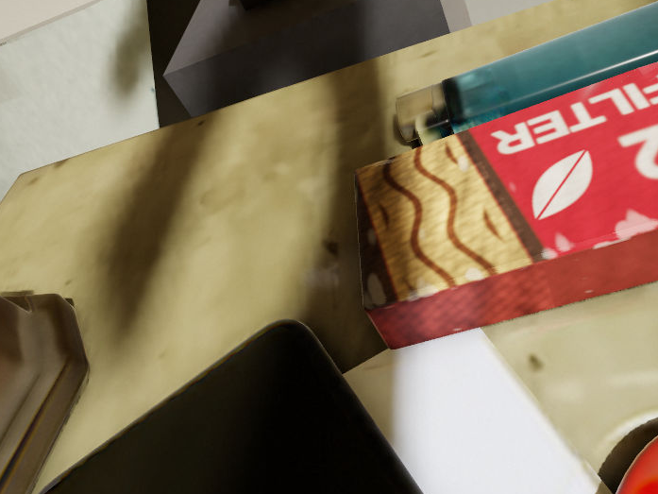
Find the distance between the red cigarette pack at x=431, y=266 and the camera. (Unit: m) 0.123 m
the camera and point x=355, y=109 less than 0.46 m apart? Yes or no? Yes
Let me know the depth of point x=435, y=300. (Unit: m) 0.121 m
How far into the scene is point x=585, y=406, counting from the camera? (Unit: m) 0.111 m
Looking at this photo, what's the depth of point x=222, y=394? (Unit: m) 0.138 m
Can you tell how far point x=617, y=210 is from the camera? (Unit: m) 0.114 m
